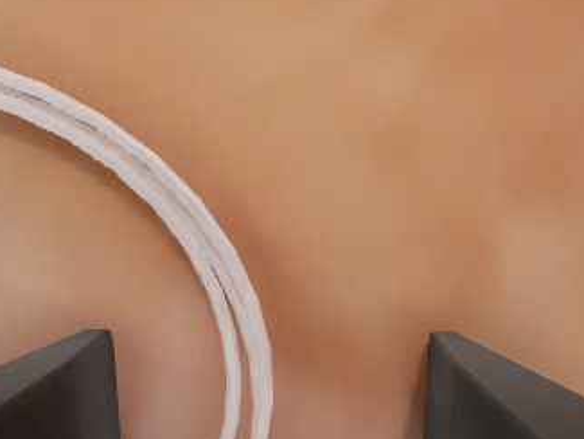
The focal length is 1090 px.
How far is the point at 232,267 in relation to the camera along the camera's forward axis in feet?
0.310

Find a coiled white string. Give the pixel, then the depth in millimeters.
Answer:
(220, 254), 96 millimeters

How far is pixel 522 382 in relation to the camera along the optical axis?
0.248 feet

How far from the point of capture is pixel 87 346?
9.0cm

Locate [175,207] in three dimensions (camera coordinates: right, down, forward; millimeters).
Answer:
(-10, -1, 94)

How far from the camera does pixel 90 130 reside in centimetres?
9.1

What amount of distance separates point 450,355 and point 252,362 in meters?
0.022

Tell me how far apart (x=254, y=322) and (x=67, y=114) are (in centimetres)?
2.4

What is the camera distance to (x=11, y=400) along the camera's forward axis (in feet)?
0.230

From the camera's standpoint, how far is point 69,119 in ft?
0.297

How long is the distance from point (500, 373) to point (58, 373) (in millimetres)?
32

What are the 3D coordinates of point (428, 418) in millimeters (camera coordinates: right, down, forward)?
(12, 18, 100)

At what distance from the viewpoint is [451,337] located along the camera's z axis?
95 mm

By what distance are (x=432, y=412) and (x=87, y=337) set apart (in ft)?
0.102

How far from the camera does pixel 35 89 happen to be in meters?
0.088
